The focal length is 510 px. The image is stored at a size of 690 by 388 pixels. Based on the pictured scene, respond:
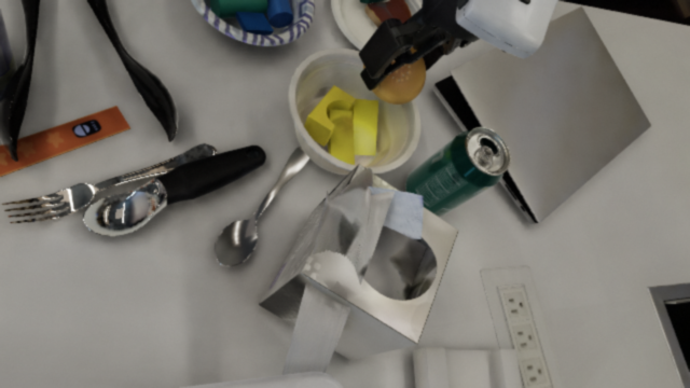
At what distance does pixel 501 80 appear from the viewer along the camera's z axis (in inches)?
26.90

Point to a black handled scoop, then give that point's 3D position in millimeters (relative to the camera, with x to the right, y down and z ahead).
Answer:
(115, 216), at (-208, 20, 461)

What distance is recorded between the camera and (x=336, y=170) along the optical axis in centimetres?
55.4

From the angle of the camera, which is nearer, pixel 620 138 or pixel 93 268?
pixel 93 268

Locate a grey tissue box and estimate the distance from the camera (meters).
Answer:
(381, 255), 0.467 meters

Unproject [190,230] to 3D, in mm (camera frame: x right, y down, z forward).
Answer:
(-149, 35, 488)

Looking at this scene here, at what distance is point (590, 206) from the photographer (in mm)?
722

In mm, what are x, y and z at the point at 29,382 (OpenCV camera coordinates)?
(-245, 146, 395)

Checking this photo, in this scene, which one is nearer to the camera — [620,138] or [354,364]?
[354,364]

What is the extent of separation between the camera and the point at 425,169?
1.836 ft

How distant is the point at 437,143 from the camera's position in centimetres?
65.4

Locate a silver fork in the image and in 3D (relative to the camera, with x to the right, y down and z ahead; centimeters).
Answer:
(81, 193), at (-23.7, 0.0, 45.6)

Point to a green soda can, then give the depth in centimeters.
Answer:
(488, 158), 51.0 centimeters

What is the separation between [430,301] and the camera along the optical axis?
1.347 feet

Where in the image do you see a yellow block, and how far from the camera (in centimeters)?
(367,125), 59.0 centimeters

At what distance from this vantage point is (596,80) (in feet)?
2.577

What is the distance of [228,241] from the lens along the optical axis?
49.3 centimetres

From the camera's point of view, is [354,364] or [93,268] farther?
[354,364]

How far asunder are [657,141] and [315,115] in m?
0.628

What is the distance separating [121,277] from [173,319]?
59 millimetres

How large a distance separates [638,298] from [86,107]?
716mm

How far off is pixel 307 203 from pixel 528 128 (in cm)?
33.1
